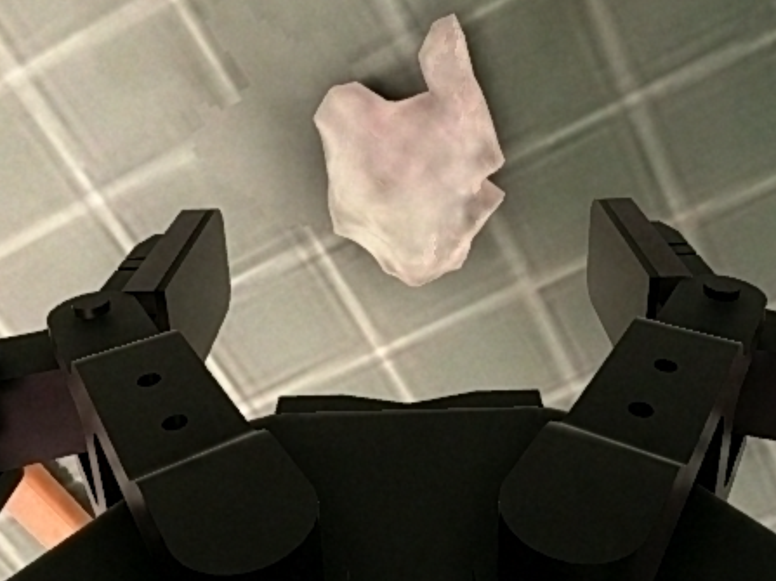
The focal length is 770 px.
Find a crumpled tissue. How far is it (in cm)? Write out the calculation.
Pixel: (388, 196)
Opposite edges: (328, 184), (494, 131)
Size in pixels = √((494 − 328)² + (184 − 131)²) = 174 px
Actual size ≈ 4.3 cm
Depth = focal length × actual size / size in pixels = 770 × 4.3 / 174 = 19.0 cm
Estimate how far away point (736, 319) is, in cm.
10.2
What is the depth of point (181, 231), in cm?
13.7
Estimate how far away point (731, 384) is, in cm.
8.7
